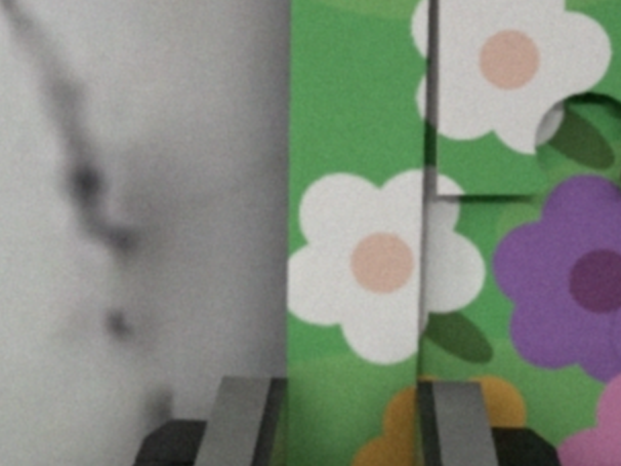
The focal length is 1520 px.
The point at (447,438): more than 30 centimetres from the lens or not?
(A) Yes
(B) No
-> B
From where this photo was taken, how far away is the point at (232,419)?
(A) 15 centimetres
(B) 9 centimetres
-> A
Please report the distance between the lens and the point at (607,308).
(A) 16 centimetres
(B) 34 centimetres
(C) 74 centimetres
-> A
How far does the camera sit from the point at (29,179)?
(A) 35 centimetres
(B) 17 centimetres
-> B
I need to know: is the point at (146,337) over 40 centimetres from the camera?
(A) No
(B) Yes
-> A
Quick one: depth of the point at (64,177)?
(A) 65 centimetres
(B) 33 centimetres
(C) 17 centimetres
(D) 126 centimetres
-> C
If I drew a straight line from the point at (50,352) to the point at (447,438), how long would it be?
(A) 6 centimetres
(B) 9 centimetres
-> A
